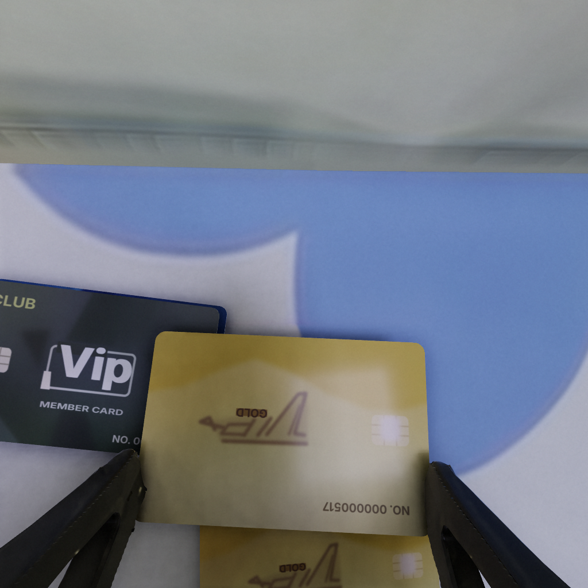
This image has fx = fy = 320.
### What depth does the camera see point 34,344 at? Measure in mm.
I'd say 113 millimeters.

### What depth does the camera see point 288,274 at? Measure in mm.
I'd say 127 millimeters.

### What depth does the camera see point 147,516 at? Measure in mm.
I'd say 91 millimeters.

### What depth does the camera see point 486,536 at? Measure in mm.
I'd say 64 millimeters.

